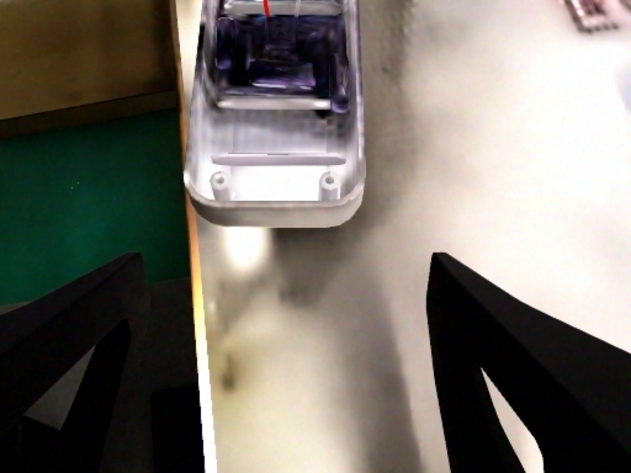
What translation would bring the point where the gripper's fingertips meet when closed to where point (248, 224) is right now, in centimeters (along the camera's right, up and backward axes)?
(-1.0, 1.1, -1.8)

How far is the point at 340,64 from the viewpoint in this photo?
0.17 meters

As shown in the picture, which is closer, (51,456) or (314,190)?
(51,456)

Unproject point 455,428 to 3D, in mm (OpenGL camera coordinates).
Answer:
(25, -34, -108)

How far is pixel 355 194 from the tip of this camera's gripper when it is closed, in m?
0.03

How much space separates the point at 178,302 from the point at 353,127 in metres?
0.56

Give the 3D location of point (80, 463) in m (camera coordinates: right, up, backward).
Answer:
(-0.040, -0.039, -0.104)

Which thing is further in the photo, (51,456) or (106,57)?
(106,57)

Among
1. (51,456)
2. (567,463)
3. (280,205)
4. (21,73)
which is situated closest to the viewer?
(567,463)

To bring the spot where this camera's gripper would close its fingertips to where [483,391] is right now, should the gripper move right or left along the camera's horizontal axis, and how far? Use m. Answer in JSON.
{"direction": "right", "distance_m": 0.037}

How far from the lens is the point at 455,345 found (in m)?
0.12

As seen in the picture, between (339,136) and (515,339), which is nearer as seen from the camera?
(515,339)

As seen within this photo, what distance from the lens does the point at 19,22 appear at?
2.425 ft

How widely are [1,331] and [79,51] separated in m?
0.70

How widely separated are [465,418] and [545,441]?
0.04 meters

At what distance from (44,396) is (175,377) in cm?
13.6

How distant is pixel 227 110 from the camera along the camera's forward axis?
16.9cm

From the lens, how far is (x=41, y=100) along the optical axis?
0.66m

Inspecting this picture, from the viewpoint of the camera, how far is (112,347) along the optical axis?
11.6cm

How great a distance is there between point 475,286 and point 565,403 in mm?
38

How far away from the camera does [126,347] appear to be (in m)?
0.12

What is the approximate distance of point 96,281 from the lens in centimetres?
10.4

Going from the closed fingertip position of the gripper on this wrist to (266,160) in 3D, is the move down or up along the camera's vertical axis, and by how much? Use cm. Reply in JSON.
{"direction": "up", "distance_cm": 2.8}

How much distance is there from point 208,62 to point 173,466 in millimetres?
525

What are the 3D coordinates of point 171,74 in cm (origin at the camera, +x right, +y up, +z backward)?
(-16.0, 18.0, -68.0)

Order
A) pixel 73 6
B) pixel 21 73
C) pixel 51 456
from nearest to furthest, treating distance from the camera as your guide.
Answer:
pixel 51 456 → pixel 21 73 → pixel 73 6

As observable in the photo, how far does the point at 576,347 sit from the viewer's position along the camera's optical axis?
0.250 ft
